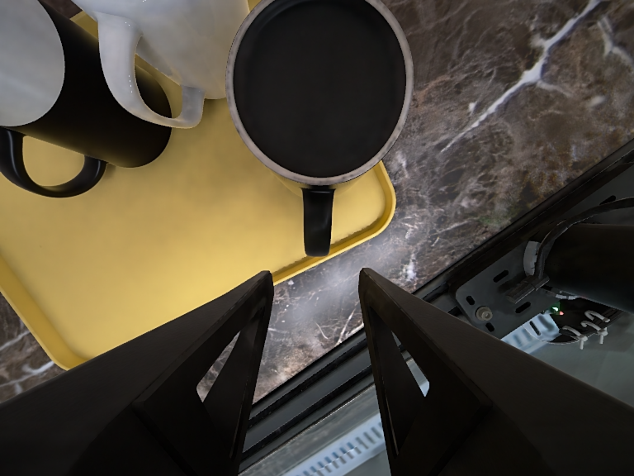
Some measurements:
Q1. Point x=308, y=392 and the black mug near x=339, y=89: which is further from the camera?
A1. Point x=308, y=392 sits farther back.

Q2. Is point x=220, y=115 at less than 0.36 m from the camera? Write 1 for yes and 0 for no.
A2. 1

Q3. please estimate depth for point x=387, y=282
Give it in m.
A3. Roughly 0.073 m.

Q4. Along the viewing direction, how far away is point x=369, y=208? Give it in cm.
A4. I'd say 18.4 cm.

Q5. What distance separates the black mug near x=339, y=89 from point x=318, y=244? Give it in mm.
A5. Best guess: 74 mm.

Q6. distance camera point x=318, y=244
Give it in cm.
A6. I'd say 10.7 cm.

